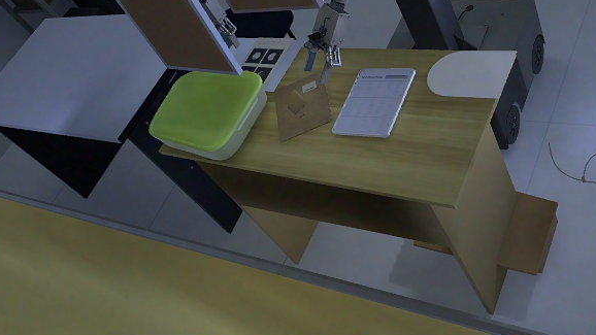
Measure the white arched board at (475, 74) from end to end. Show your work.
Physical size ≈ 20.4 cm
Endpoints: (428, 74), (508, 74)
Apparent size = 508 − 428 = 80 px
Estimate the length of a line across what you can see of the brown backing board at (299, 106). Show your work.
Physical size ≈ 15.8 cm
Endpoints: (277, 116), (327, 95)
Apparent size = √((327 − 277)² + (116 − 95)²) = 54 px
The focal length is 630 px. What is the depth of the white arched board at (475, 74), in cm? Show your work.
Distance = focal length × physical size ÷ apparent size = 630 × 20.4 ÷ 80 = 160.7 cm
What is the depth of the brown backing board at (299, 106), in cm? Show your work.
Distance = focal length × physical size ÷ apparent size = 630 × 15.8 ÷ 54 = 184.3 cm
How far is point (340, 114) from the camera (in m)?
1.669
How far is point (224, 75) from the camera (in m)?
1.904
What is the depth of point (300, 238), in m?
2.383
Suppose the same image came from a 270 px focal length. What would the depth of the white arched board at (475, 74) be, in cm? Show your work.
Distance = focal length × physical size ÷ apparent size = 270 × 20.4 ÷ 80 = 68.8 cm
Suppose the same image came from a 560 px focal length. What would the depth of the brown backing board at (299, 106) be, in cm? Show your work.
Distance = focal length × physical size ÷ apparent size = 560 × 15.8 ÷ 54 = 163.9 cm
